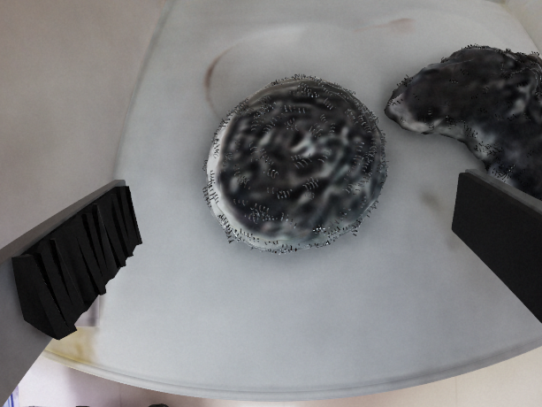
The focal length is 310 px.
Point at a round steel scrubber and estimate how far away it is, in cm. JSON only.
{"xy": [263, 188], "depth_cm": 11.8}
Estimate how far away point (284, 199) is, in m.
0.116
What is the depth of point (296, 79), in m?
0.153
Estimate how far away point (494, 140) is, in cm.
14.7
